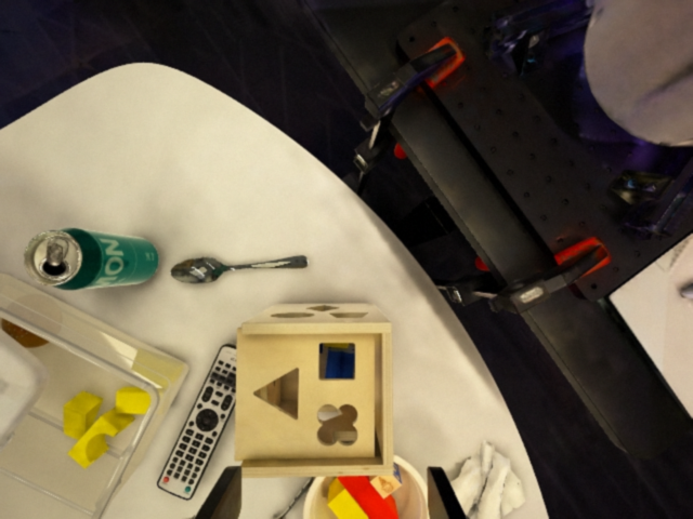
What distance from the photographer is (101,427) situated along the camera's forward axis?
1.193ft

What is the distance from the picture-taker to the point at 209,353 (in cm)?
40.4

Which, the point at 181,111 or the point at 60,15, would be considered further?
the point at 60,15

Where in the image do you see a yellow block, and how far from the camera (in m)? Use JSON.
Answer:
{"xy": [86, 447], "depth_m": 0.363}

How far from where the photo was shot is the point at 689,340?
0.265 metres

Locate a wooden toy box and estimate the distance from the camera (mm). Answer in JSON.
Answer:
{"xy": [269, 417], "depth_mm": 275}

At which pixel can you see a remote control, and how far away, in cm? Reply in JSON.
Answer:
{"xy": [221, 403], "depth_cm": 38.0}

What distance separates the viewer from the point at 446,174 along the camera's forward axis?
274mm

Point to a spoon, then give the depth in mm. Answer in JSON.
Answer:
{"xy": [200, 271], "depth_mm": 402}

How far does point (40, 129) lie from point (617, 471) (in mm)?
1987

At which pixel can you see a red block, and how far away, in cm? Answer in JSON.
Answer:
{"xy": [382, 510], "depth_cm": 36.5}

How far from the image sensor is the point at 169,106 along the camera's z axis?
414mm

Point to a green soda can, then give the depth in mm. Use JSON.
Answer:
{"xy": [77, 254], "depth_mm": 288}

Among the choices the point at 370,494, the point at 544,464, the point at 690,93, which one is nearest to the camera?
the point at 690,93

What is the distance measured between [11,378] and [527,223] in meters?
0.505

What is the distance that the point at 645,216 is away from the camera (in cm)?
24.1

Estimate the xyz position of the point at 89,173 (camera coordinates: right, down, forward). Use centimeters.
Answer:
(-36.2, -12.1, 40.8)

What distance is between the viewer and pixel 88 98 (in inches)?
16.19

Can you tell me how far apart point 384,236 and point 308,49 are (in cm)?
115.3

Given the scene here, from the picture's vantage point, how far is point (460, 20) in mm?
268

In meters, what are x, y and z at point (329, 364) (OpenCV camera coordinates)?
(-0.021, 0.131, 0.360)

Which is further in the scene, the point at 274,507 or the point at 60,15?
the point at 60,15

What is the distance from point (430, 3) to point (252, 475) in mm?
474
